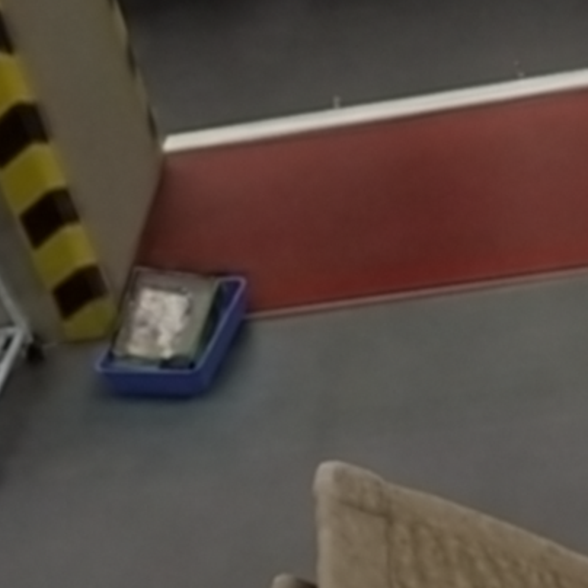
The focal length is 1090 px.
Depth to the blue bin at x=156, y=384, please.
Answer:
2.13 meters.
Next, the distance between the blue bin at x=156, y=384 and point x=376, y=326.
Answer:
0.45 meters.
Determine whether point x=520, y=357 is positioned at a distance of less than 0.8 meters from the camera.
Answer:
No.
closest to cam between point x=376, y=326 and point x=120, y=579?
Answer:
Point x=120, y=579.
What's the z-distance of point x=22, y=514 from the camera?
Answer:
1.96 meters.
